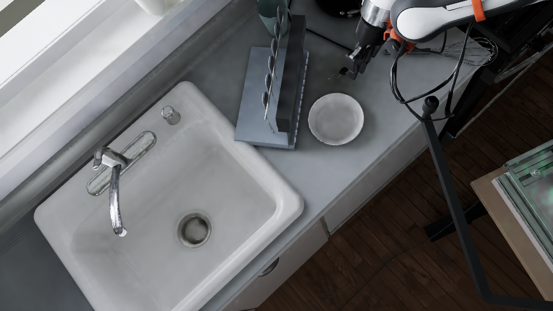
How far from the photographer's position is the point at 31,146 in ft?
3.979

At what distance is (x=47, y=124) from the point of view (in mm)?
1150

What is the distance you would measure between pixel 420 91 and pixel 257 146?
19.30 inches

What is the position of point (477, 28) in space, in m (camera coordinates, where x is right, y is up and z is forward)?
(0.570, 0.360, 1.283)

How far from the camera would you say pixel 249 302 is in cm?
165.8

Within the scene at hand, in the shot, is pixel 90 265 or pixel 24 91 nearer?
pixel 24 91

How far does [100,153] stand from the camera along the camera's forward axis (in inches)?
47.43

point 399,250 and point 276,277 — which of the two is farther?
point 399,250

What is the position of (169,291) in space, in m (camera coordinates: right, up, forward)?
(-0.332, -0.423, 1.408)

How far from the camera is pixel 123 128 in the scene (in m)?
1.396

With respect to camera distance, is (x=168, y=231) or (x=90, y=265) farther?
(x=168, y=231)

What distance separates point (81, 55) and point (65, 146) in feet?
0.967

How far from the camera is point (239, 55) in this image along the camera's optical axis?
1.407m

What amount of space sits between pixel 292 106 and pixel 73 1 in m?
0.660

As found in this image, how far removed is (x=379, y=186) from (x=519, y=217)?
0.659 metres

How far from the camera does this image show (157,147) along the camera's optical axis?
4.429ft

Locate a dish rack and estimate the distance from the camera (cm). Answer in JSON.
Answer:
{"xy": [273, 90], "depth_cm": 132.3}

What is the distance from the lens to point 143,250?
4.792 ft

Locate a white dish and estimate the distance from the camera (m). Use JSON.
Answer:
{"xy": [329, 114], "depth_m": 1.300}
